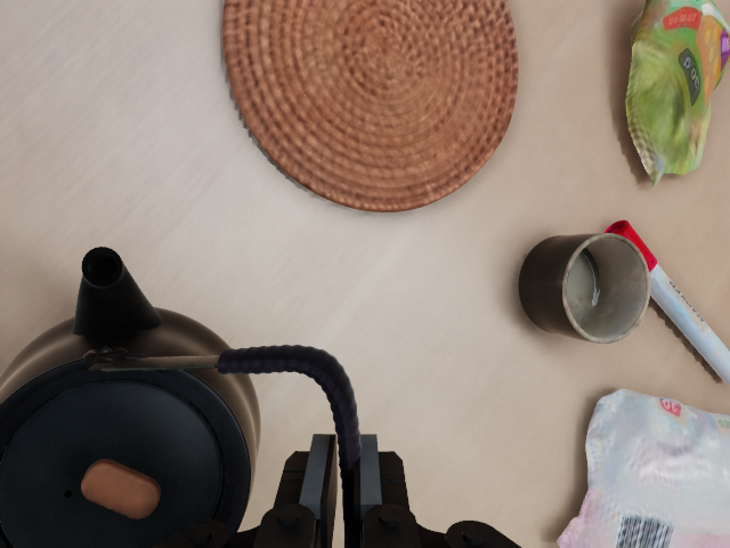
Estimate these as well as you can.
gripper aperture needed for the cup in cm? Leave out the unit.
6.9
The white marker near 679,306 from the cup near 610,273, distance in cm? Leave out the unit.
6.1
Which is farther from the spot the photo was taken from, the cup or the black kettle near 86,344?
cup
